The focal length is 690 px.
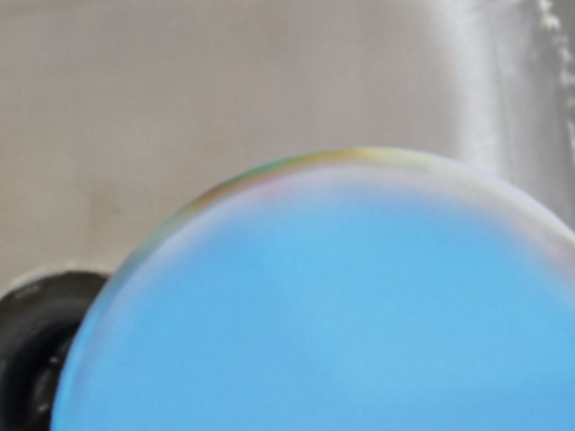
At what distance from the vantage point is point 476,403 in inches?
2.64

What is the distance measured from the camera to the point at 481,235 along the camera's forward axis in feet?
0.224

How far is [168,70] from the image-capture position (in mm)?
241

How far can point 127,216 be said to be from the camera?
0.793 feet

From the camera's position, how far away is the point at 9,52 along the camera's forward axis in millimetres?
246

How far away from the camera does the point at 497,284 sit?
0.222 feet

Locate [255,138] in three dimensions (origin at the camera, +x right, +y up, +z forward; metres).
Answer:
(-0.011, 0.027, 0.238)

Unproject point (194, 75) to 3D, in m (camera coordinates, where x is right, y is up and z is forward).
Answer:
(-0.033, 0.050, 0.240)

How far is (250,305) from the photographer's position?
6.9 cm

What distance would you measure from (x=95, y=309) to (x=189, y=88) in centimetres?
17.9

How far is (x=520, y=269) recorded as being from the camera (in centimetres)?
6.8

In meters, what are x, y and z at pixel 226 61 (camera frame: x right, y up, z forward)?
(-0.022, 0.055, 0.240)

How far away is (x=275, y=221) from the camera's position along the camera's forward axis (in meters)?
0.070
